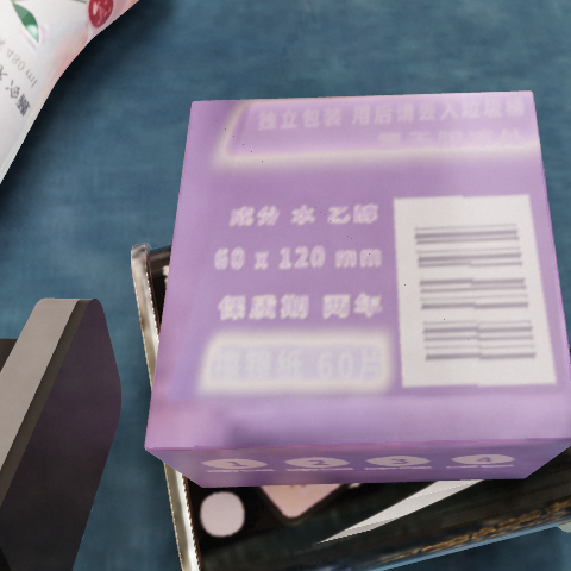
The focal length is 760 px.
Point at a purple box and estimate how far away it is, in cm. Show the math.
Location: (374, 284)
Opposite edges: (165, 295), (560, 283)
Size in pixels = √((560 − 165)² + (295 − 283)²) = 395 px
Real size ≈ 6.8 cm
Distance from the camera = focal length × real size ÷ size in pixels = 760 × 6.8 ÷ 395 = 13.1 cm
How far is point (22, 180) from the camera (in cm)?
24.8
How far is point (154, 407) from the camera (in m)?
0.124
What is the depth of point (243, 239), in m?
0.135
